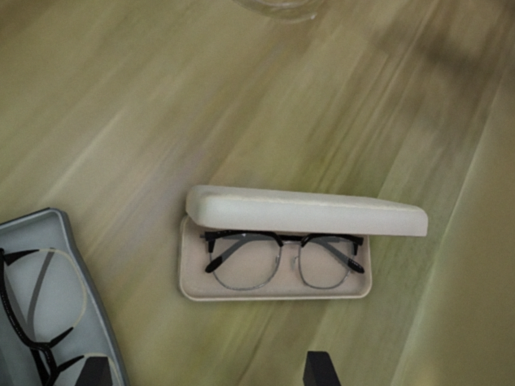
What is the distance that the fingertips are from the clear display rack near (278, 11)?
The fingertips are 30.2 cm from the clear display rack near (278, 11).
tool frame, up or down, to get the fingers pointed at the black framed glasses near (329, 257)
In the gripper's frame, pointing straight at the black framed glasses near (329, 257) requires the gripper to move down.
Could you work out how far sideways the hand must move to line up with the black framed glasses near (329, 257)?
Looks like 9.3 cm to the right.
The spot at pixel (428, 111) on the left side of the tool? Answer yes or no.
No.
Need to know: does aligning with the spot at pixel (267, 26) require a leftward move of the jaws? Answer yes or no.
No.
